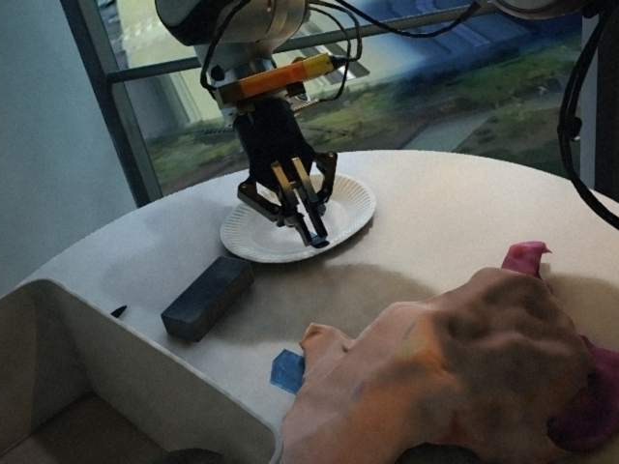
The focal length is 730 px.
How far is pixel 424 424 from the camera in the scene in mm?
643

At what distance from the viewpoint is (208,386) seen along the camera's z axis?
55.7 cm

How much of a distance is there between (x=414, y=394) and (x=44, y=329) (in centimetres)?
38.8

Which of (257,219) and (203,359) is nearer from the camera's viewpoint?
(203,359)

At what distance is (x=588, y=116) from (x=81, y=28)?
1.579 meters

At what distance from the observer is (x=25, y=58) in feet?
5.719

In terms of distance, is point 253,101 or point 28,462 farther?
point 253,101

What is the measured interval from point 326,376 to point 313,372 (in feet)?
0.086

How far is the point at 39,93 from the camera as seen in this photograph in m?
1.787

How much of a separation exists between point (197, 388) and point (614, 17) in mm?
1926

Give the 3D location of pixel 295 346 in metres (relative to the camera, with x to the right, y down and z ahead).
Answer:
(-0.016, 0.129, 0.817)

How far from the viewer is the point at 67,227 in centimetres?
183.4

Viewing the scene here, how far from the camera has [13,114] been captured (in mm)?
1645

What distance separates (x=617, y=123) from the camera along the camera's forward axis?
90.48 inches

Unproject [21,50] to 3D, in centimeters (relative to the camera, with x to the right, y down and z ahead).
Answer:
(-68.5, -43.2, 172.9)

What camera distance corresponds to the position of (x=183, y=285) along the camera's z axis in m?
0.960

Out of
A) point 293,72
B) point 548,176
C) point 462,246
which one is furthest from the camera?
point 548,176
